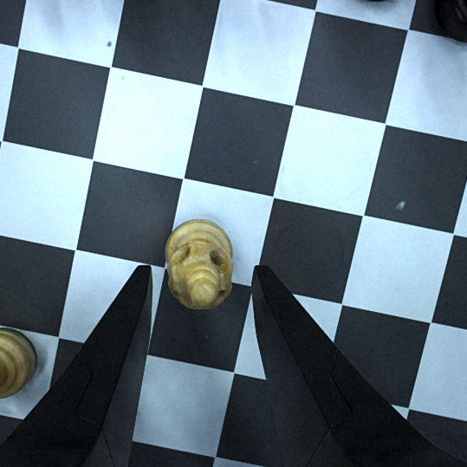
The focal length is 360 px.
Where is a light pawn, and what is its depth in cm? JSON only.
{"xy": [197, 266], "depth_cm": 10.3}
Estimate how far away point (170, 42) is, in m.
0.152
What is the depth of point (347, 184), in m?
0.156
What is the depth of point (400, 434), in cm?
6.4
